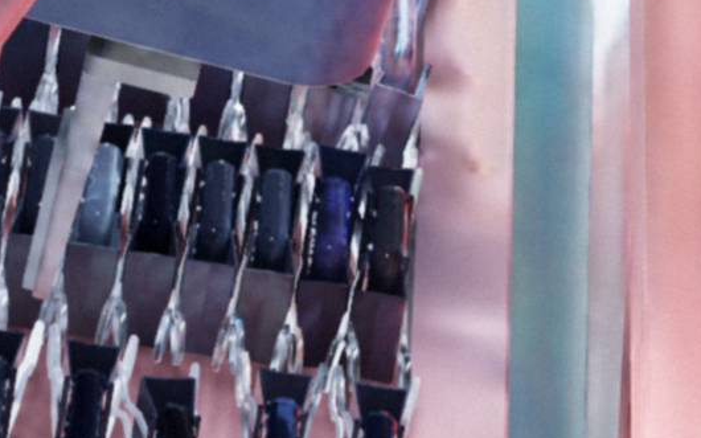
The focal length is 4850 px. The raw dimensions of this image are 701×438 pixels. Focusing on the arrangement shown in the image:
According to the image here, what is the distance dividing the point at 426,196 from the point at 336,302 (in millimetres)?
80

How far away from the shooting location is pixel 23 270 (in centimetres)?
133.7

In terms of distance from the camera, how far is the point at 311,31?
115.1 centimetres

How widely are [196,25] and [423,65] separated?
0.314 meters

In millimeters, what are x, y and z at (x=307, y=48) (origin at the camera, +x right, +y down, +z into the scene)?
(-10, -41, 1154)

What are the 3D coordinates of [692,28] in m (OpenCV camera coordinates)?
(0.102, -0.057, 1.450)

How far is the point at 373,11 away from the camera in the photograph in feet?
3.784

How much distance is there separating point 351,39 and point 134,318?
0.211m

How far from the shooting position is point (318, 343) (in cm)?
135.1

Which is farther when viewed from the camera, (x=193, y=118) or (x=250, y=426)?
(x=193, y=118)

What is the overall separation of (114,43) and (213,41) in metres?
0.026

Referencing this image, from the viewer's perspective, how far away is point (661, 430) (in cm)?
129.4

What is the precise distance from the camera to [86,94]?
118.2cm

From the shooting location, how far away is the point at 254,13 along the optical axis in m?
1.150

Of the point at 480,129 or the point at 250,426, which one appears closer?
the point at 250,426

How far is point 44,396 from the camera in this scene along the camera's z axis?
132.9 centimetres

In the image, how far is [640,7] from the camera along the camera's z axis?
4.789ft

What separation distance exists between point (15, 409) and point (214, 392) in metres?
0.064

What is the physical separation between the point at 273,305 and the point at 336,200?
39 mm

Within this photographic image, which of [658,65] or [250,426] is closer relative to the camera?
[250,426]

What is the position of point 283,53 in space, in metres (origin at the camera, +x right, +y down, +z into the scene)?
(-0.016, -0.039, 1.156)
